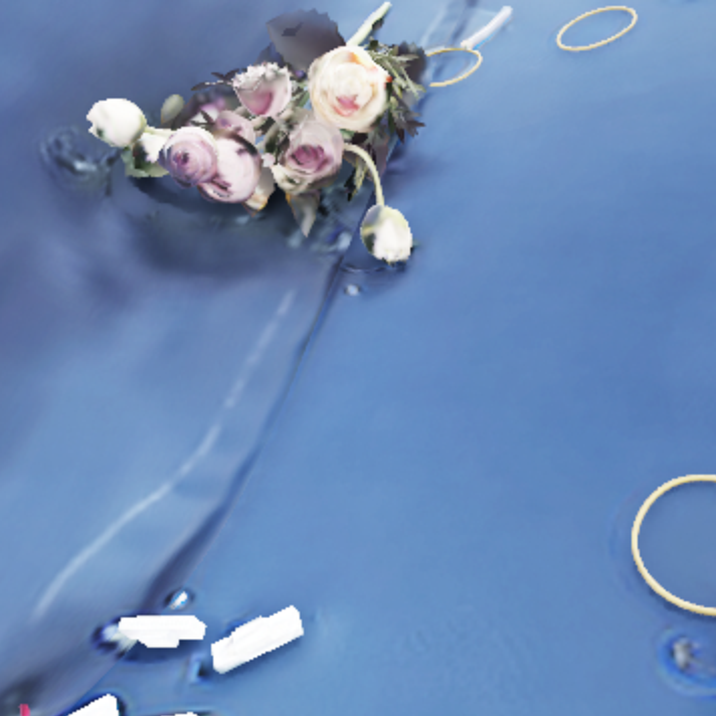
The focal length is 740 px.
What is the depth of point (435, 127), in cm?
41.6
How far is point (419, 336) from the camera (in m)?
0.304
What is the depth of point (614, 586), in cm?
20.6
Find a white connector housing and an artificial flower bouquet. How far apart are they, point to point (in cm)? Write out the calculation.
White connector housing: at (171, 628), depth ≈ 24.1 cm
Artificial flower bouquet: at (228, 121), depth ≈ 38.7 cm
Gap across the image ≈ 21.3 cm
Depth gap = 38.7 − 24.1 = 14.6 cm
Total distance = √(gap across the image² + depth gap²) = √(21.3² + 14.6²) = 25.8 cm
